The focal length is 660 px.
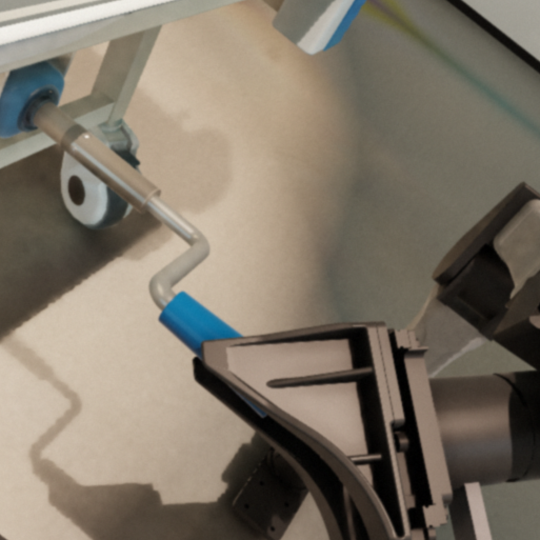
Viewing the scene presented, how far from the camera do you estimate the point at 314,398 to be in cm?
30.7

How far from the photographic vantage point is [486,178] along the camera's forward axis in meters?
1.80

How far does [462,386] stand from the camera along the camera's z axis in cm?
32.9

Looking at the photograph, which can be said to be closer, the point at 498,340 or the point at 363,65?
the point at 498,340

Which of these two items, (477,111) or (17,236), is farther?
(477,111)

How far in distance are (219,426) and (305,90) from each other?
1008mm

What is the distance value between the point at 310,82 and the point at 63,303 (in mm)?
1015

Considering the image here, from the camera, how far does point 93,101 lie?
0.83 m

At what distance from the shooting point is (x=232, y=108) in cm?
138.7

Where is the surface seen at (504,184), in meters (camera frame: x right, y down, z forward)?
(0.644, -0.233, 1.837)

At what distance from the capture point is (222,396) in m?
0.33

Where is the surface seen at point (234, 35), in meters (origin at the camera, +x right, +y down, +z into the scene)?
(-0.088, -0.570, 1.615)

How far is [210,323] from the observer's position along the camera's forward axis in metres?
0.32

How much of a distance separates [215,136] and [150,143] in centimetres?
16.3

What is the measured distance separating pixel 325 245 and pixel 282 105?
1.413 ft

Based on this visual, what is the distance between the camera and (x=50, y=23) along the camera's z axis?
280mm

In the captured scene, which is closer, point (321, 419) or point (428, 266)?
point (321, 419)

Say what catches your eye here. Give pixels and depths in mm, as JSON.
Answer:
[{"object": "bed crank", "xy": [186, 315], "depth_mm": 319}]
